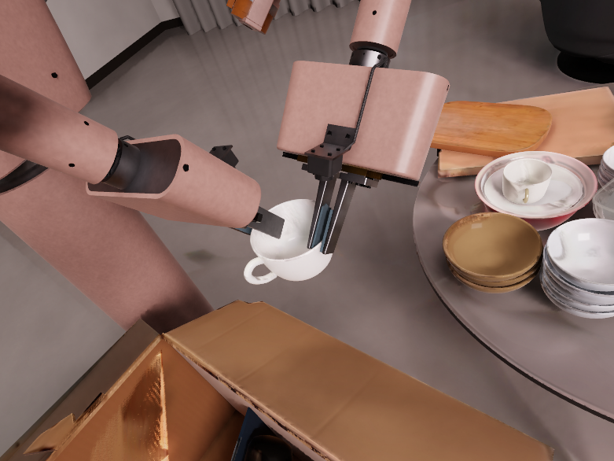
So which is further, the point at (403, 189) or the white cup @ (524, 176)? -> the point at (403, 189)
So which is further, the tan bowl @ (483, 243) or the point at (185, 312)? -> the point at (185, 312)
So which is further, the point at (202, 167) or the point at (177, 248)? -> the point at (177, 248)
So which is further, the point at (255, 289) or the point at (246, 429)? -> the point at (255, 289)
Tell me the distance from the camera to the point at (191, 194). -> about 0.27 m
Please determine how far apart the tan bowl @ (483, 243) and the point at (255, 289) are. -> about 0.89 m
